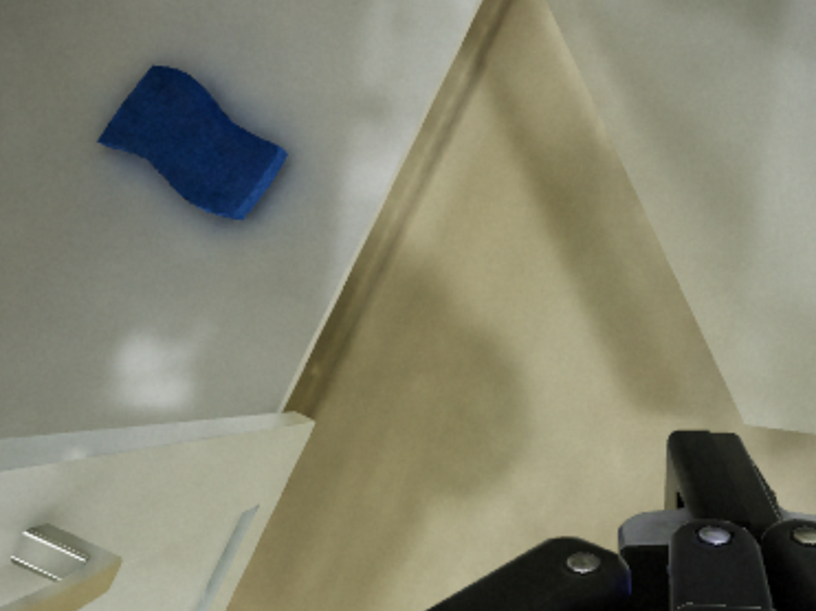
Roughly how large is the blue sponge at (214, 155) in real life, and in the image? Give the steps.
True size ≈ 11.8 cm
Endpoints: (127, 97), (265, 189)
Size in pixels = √((265 - 127)² + (189 - 97)²) = 166 px
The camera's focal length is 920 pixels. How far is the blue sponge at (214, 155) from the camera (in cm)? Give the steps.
Depth = focal length · true size / size in pixels = 920 · 11.8 / 166 = 65.4 cm
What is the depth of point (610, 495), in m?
0.788
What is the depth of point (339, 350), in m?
0.794
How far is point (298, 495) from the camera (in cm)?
77.8
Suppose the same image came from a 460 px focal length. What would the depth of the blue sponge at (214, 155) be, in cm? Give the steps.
Depth = focal length · true size / size in pixels = 460 · 11.8 / 166 = 32.7 cm
